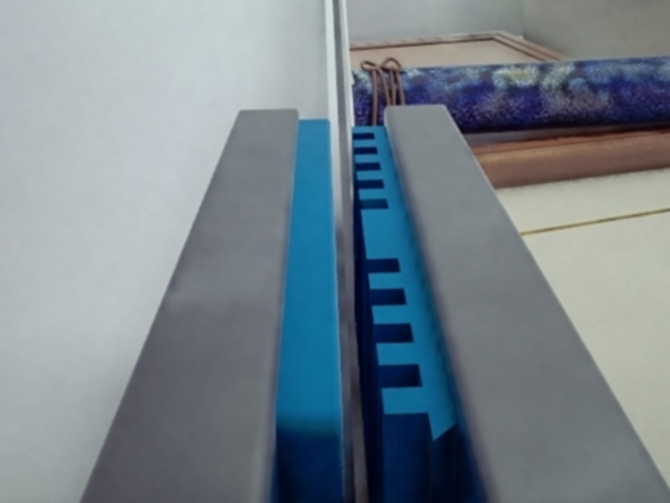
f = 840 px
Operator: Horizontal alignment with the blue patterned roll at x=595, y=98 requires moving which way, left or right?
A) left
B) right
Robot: B
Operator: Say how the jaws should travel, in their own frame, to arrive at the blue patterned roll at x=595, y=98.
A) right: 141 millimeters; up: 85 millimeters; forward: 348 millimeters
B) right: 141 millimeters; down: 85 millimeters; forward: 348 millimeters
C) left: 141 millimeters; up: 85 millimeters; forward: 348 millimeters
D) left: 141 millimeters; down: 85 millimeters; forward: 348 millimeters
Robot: B
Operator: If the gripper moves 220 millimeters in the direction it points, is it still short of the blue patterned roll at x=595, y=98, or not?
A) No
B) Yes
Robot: B
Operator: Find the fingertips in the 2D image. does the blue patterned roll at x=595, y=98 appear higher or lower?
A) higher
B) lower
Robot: A
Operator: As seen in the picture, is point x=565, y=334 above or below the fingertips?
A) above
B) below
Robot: B
